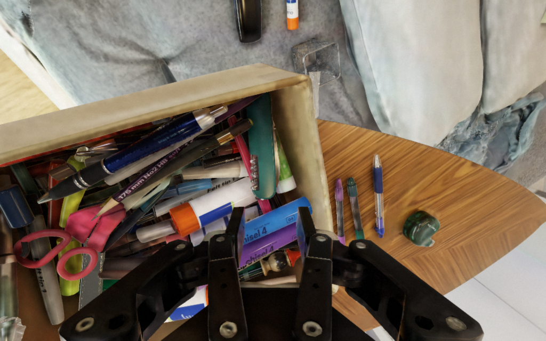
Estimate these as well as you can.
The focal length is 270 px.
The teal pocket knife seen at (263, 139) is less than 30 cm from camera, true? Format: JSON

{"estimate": true}

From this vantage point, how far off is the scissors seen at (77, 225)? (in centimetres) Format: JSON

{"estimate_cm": 20.8}

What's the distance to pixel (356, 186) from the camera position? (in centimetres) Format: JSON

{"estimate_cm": 34.6}

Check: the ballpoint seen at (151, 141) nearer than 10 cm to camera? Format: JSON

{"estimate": false}

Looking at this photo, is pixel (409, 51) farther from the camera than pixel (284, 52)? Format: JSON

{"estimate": false}

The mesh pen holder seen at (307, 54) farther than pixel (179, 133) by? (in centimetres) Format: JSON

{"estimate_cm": 46.2}

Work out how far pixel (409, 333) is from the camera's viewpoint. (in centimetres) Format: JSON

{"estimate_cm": 8.7}

